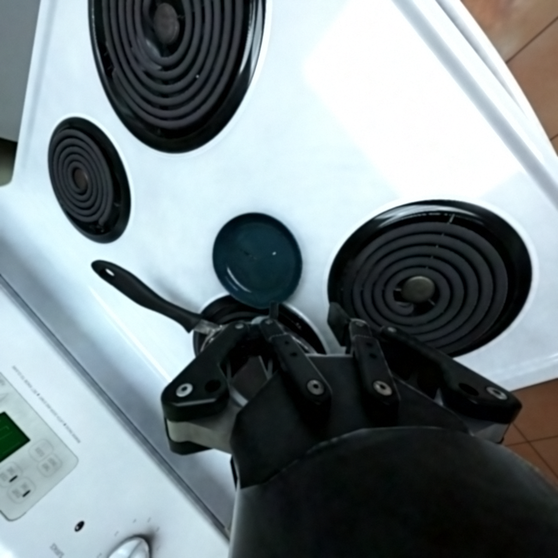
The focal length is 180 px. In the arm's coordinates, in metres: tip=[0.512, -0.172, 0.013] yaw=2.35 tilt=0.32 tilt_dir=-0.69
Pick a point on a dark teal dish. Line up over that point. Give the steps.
Dark teal dish: pixel (245, 262)
Going straight down, the gripper lands at: (311, 285)
Gap right in the image ~ -0.096 m
Gap up in the image ~ 0.022 m
Image right, in the arm's axes = (cos(yaw), sin(yaw)) = (cos(2.35), sin(2.35)) = (-0.703, 0.711)
Image up, in the arm's axes = (-sin(yaw), cos(yaw)) = (-0.711, -0.703)
Move = gap right * image right + gap up * image up = -0.096 * (-0.703, 0.711) + 0.022 * (-0.711, -0.703) = (0.052, -0.084) m
Target = tip + move = (0.512, -0.172) + (0.052, -0.084) = (0.564, -0.256) m
Distance to move = sqrt(0.052**2 + (-0.084)**2) = 0.099 m
Lined up already (within 0.02 m)? 0.099 >= 0.02, so no
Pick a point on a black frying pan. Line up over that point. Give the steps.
Black frying pan: pixel (153, 302)
Going straight down, the gripper lands at: (311, 285)
Gap right in the image ~ -0.180 m
Gap up in the image ~ -0.023 m
Image right, in the arm's axes = (cos(yaw), sin(yaw)) = (cos(2.35), sin(2.35)) = (-0.703, 0.711)
Image up, in the arm's axes = (-sin(yaw), cos(yaw)) = (-0.711, -0.703)
Move = gap right * image right + gap up * image up = -0.180 * (-0.703, 0.711) + (-0.023) * (-0.711, -0.703) = (0.143, -0.112) m
Target = tip + move = (0.512, -0.172) + (0.143, -0.112) = (0.655, -0.284) m
Distance to move = sqrt(0.143**2 + (-0.112)**2) = 0.182 m
Lined up already (within 0.02 m)? 0.182 >= 0.02, so no
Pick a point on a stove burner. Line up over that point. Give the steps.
Stove burner: pixel (165, 14)
Going straight down, the gripper lands at: (311, 285)
Gap right in the image ~ -0.189 m
Gap up in the image ~ 0.289 m
Image right, in the arm's axes = (cos(yaw), sin(yaw)) = (cos(2.35), sin(2.35)) = (-0.703, 0.711)
Image up, in the arm's axes = (-sin(yaw), cos(yaw)) = (-0.711, -0.703)
Move = gap right * image right + gap up * image up = -0.189 * (-0.703, 0.711) + 0.289 * (-0.711, -0.703) = (-0.073, -0.338) m
Target = tip + move = (0.512, -0.172) + (-0.073, -0.338) = (0.439, -0.510) m
Distance to move = sqrt((-0.073)**2 + (-0.338)**2) = 0.346 m
Lined up already (within 0.02 m)? 0.346 >= 0.02, so no
